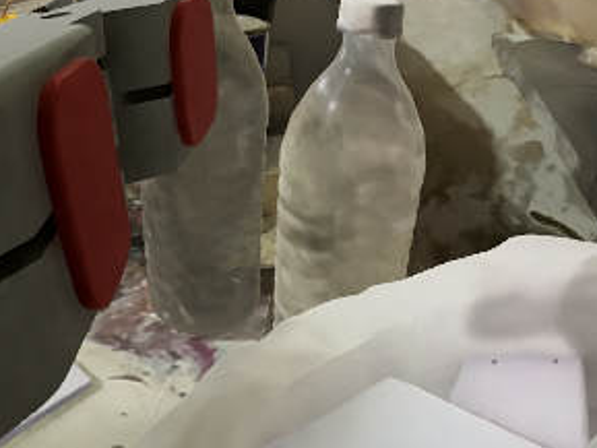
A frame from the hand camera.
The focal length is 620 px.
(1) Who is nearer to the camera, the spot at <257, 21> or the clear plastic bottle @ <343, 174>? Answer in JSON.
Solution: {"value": "clear plastic bottle @ <343, 174>"}
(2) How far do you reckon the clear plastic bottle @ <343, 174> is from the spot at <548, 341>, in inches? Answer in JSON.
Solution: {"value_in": 4.7}
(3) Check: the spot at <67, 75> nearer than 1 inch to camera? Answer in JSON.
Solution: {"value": false}
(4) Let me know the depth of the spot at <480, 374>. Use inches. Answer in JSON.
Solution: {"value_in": 10.0}
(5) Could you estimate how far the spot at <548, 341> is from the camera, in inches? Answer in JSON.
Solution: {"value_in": 9.9}
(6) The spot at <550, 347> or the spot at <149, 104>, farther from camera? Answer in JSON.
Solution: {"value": "spot at <550, 347>"}
